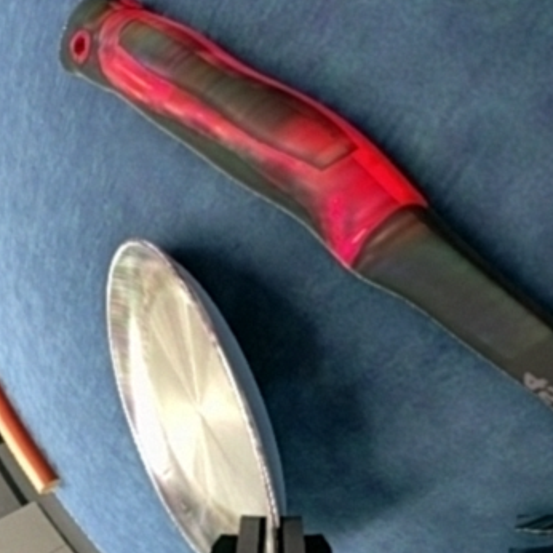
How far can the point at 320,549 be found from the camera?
97 millimetres

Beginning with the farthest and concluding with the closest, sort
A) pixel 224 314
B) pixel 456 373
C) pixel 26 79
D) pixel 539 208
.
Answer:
pixel 26 79
pixel 224 314
pixel 456 373
pixel 539 208

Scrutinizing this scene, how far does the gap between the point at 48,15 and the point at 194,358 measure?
0.203 meters

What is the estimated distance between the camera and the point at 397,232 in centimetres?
9.6

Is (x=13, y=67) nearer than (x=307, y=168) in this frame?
No

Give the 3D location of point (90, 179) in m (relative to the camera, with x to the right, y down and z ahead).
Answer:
(-0.090, -0.045, 0.196)

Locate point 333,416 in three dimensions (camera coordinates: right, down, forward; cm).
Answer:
(1.9, 4.8, 14.7)

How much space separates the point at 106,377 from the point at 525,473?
0.679ft

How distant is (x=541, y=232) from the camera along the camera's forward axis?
97 mm

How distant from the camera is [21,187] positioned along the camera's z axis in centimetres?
24.4

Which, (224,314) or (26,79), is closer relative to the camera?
(224,314)

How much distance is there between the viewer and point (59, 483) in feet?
1.129

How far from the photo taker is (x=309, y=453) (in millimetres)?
158

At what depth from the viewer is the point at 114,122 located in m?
0.177

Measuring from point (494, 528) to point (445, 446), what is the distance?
3.9 cm

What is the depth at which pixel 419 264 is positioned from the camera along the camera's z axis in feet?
0.318

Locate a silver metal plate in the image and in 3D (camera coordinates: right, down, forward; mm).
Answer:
(154, 333), at (-53, 25, 187)

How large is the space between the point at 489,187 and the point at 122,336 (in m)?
0.171
